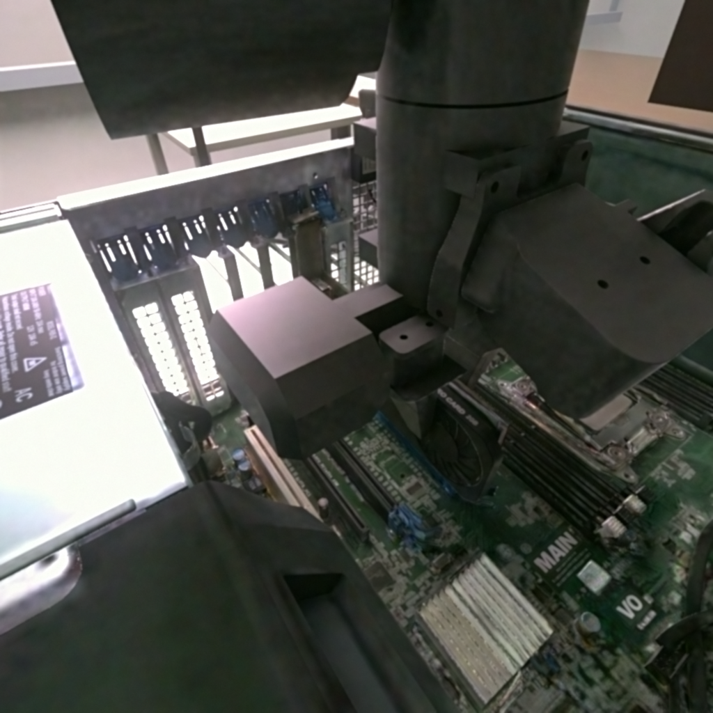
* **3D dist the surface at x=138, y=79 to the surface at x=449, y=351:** 165 millimeters.
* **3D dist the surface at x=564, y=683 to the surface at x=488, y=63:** 229 millimeters.
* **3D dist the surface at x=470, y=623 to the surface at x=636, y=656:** 73 millimeters.
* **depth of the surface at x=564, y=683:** 183 millimeters.
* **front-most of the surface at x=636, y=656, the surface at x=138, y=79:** The surface at x=138, y=79.
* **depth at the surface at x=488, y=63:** 106 millimeters.
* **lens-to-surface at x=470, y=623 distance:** 191 millimeters.
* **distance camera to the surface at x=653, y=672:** 183 millimeters.
